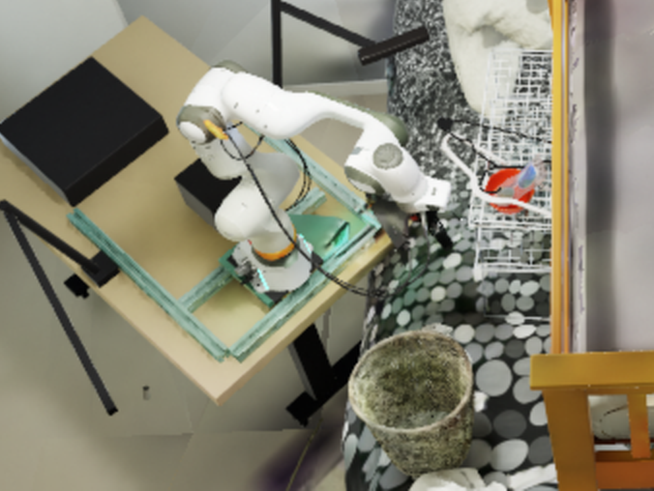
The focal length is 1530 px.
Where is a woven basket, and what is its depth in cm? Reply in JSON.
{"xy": [422, 435], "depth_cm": 341.8}
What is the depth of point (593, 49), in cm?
325.4
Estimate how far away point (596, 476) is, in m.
2.893
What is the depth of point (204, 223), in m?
4.187
